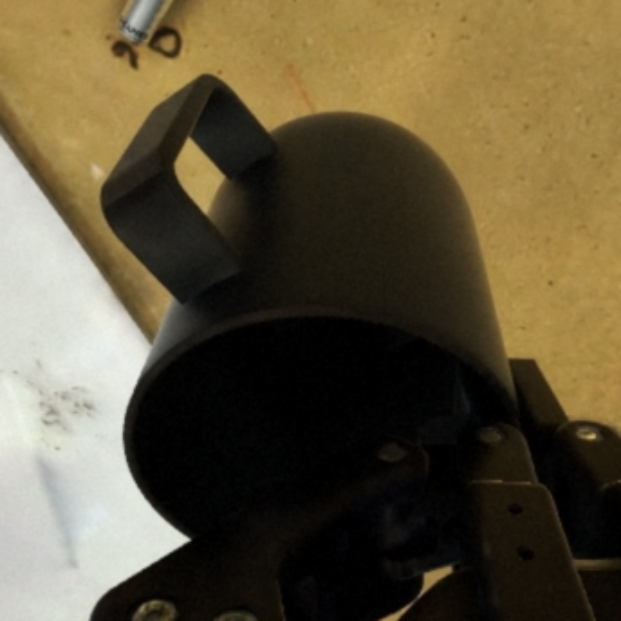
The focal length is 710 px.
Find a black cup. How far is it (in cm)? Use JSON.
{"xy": [351, 334], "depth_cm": 22.0}
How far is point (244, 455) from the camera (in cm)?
18.6
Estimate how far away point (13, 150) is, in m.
0.31
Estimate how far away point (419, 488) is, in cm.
11.6
